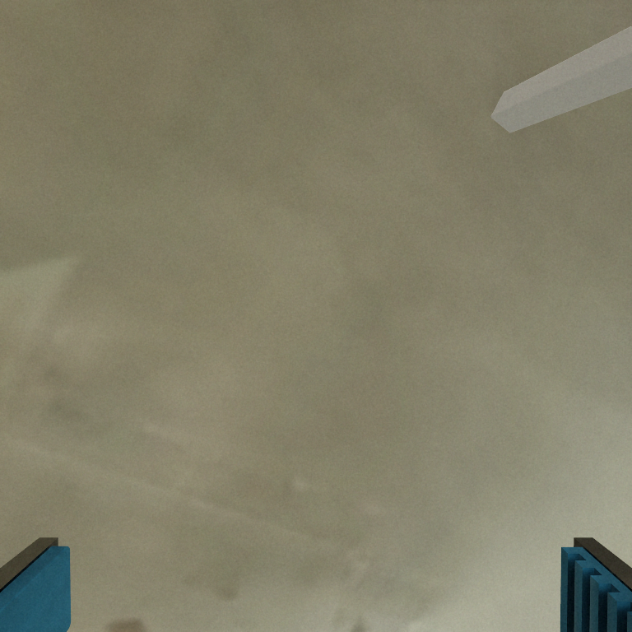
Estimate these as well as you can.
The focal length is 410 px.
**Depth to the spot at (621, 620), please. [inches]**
2.4

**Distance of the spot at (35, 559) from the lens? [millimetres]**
71

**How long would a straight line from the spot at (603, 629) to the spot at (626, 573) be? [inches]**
0.4

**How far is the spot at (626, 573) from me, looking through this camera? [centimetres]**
6.7

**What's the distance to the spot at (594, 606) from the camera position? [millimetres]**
66

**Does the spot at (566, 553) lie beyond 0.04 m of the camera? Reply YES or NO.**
YES

